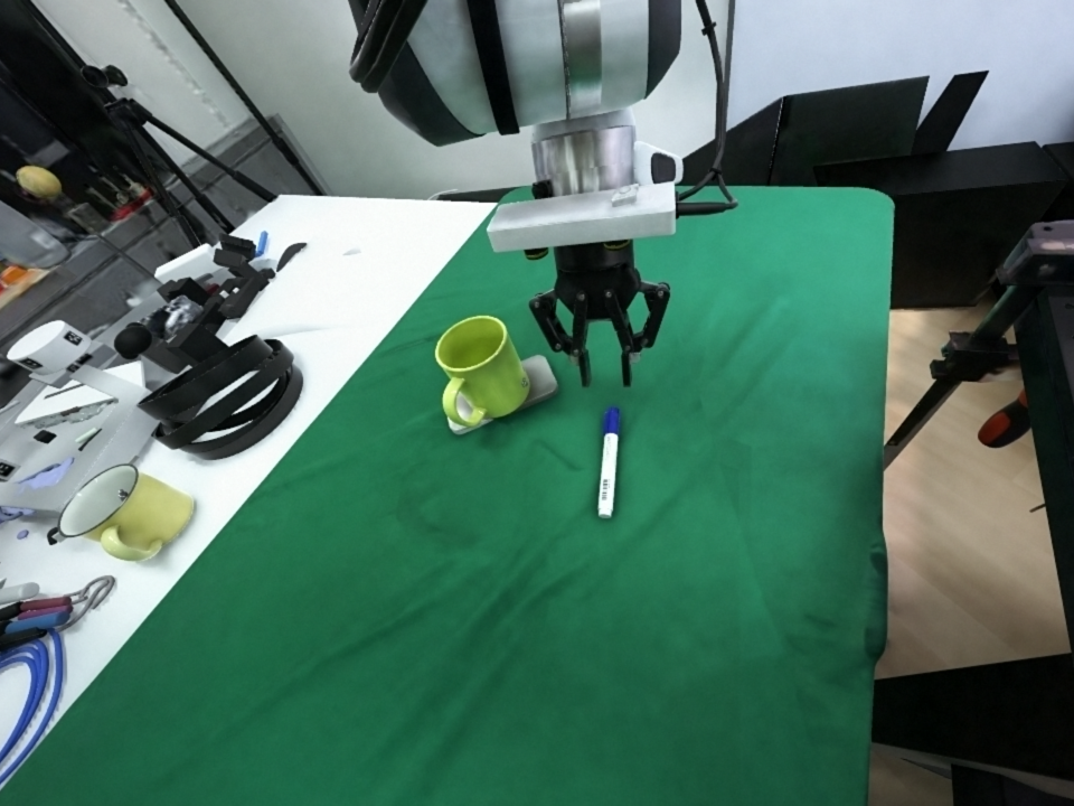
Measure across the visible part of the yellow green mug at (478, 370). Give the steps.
Real span ≈ 12.3 cm
Endpoints: (461, 321), (494, 417)
Apparent span = √((494 − 461)² + (417 − 321)²) = 102 px
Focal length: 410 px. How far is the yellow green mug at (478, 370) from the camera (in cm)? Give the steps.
Depth = focal length × real span / apparent span = 410 × 12.3 / 102 = 49.4 cm
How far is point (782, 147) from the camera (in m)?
1.27
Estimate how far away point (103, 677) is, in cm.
44.2
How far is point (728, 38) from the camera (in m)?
1.14
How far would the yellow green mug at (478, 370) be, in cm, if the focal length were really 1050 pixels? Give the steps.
Depth = focal length × real span / apparent span = 1050 × 12.3 / 102 = 126.6 cm
